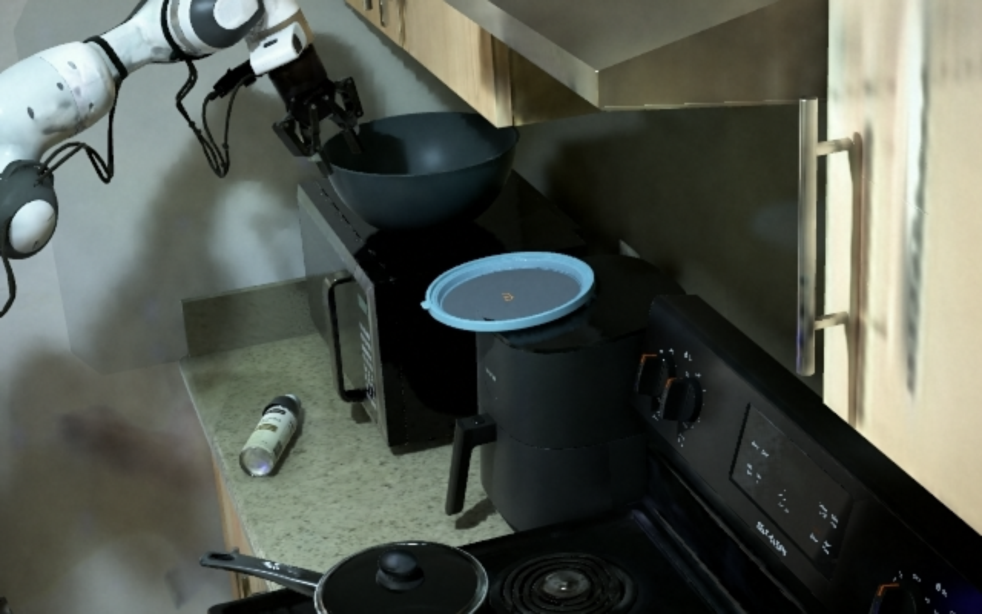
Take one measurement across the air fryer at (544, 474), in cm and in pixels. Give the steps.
Real span ≈ 21.4 cm
Edge pixels: (451, 454), (610, 488)
Span in the image = √((610 − 451)² + (488 − 454)²) = 163 px
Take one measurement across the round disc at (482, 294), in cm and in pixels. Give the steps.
Real span ≈ 22.9 cm
Edge pixels: (420, 302), (595, 281)
Span in the image = √((595 − 420)² + (302 − 281)²) = 176 px
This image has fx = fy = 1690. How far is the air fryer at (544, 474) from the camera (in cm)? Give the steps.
Depth = focal length × real span ÷ span in the image = 1690 × 21.4 ÷ 163 = 221.9 cm
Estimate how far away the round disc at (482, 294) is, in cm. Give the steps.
Depth = focal length × real span ÷ span in the image = 1690 × 22.9 ÷ 176 = 219.9 cm
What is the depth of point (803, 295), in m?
1.164
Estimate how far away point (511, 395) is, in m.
2.126
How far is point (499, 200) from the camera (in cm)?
260.7
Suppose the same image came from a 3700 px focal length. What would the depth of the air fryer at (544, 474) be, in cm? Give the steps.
Depth = focal length × real span ÷ span in the image = 3700 × 21.4 ÷ 163 = 485.8 cm
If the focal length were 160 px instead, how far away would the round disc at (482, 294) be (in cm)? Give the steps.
Depth = focal length × real span ÷ span in the image = 160 × 22.9 ÷ 176 = 20.8 cm
